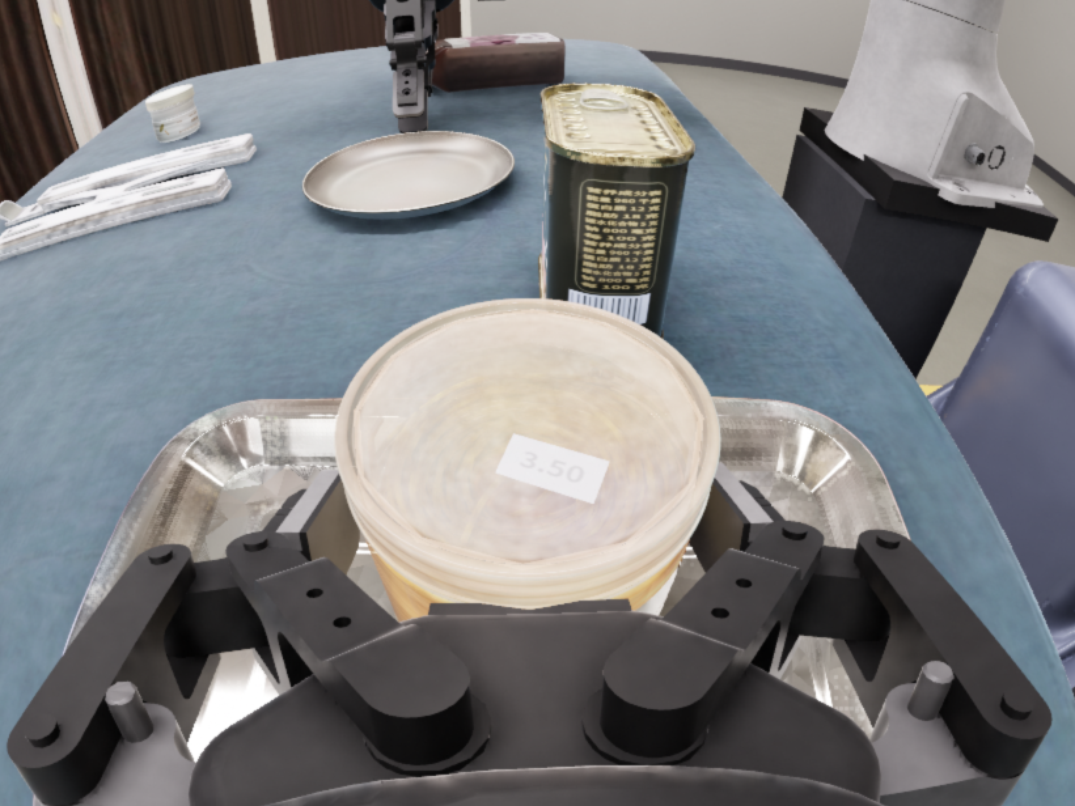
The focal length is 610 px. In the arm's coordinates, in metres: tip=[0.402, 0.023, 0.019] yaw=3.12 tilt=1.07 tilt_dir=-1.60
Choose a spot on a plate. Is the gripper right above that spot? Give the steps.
Plate: pixel (477, 164)
Going straight down, the gripper lands at: (522, 509)
Gap right in the image: about -0.023 m
Gap up in the image: about 0.310 m
Image right, in the arm's axes = (cos(yaw), sin(yaw)) = (cos(3.12), sin(3.12)) = (-1.000, 0.022)
Image up, in the arm's axes = (-sin(yaw), cos(yaw)) = (-0.022, -1.000)
Move = gap right * image right + gap up * image up = -0.023 * (-1.000, 0.022) + 0.310 * (-0.022, -1.000) = (0.016, -0.311) m
Goal = tip + move = (0.402, 0.023) + (0.016, -0.311) = (0.418, -0.288) m
Length of the move = sqrt(0.016^2 + (-0.311)^2) = 0.311 m
Lined up (within 0.02 m)? 0.311 >= 0.02, so no
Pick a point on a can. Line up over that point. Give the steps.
Can: pixel (612, 251)
Going straight down, the gripper lands at: (522, 509)
Gap right in the image: about 0.035 m
Gap up in the image: about 0.096 m
Image right, in the arm's axes = (cos(yaw), sin(yaw)) = (cos(3.12), sin(3.12)) = (-1.000, 0.022)
Image up, in the arm's axes = (-sin(yaw), cos(yaw)) = (-0.022, -1.000)
Move = gap right * image right + gap up * image up = 0.035 * (-1.000, 0.022) + 0.096 * (-0.022, -1.000) = (-0.037, -0.095) m
Goal = tip + move = (0.402, 0.023) + (-0.037, -0.095) = (0.365, -0.072) m
Length of the move = sqrt((-0.037)^2 + (-0.095)^2) = 0.102 m
Lined up already (within 0.02 m)? 0.102 >= 0.02, so no
